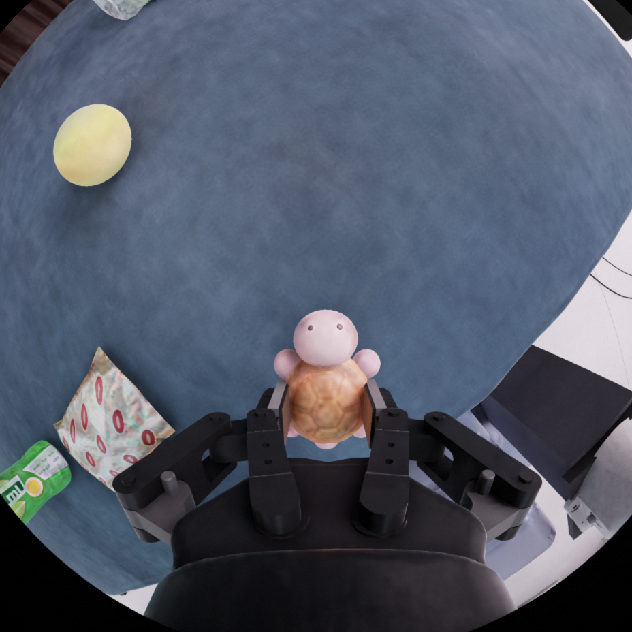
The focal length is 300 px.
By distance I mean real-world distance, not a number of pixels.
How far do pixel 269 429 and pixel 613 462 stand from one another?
0.395 meters

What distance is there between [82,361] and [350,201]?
268 mm

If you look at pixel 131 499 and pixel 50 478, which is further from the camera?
pixel 50 478

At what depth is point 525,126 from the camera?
171 mm

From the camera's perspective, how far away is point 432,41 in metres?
0.160

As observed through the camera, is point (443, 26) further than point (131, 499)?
Yes

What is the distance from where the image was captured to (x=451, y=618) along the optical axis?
0.019 m

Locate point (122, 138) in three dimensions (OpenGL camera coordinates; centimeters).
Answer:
(-13.6, 12.3, -15.0)

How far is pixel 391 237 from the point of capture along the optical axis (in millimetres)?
192

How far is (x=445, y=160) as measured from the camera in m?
0.181

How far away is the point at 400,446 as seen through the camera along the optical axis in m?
0.086

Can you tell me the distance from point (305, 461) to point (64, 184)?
0.985ft

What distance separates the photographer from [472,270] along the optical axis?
195mm

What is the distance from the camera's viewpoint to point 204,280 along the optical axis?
0.654 feet

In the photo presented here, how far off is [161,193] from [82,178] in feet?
0.209

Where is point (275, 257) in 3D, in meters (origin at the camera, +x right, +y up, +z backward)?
(-0.027, 0.039, -0.196)

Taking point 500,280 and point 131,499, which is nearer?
point 131,499

